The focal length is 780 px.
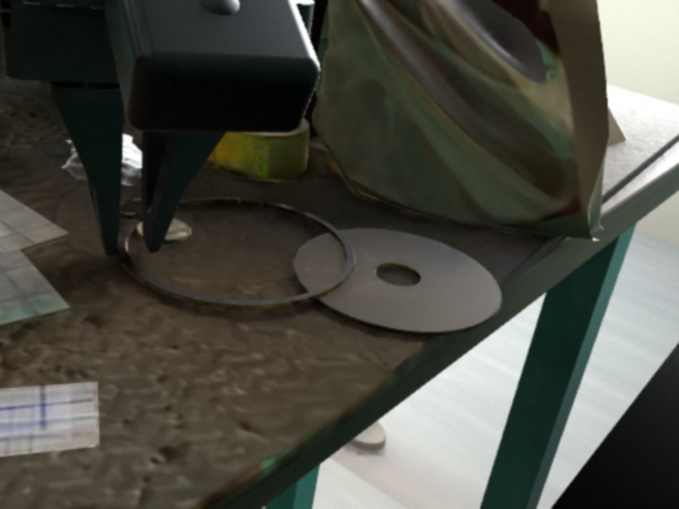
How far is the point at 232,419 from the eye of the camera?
0.230m

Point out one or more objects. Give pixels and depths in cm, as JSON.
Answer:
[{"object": "cutting disc", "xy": [464, 283], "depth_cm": 32.1}, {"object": "ring", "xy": [347, 248], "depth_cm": 32.8}]

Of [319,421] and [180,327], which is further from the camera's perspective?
[180,327]

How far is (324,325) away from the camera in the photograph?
0.926 feet

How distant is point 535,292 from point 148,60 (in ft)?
0.911

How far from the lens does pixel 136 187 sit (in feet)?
1.193

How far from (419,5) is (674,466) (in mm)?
385

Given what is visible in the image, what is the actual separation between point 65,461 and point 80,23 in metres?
0.122

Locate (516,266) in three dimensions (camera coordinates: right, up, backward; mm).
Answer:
(79, -5, -349)

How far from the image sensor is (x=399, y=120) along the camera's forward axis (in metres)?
0.367

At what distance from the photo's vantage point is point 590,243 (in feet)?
1.459

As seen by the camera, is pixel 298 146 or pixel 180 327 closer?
pixel 180 327

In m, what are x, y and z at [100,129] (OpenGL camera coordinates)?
(-0.074, 0.039, -0.245)

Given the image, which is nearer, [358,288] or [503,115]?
[358,288]

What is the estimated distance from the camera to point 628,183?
499mm

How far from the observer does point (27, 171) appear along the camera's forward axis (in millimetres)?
362

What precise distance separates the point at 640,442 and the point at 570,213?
281 millimetres

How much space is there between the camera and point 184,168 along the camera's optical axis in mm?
269
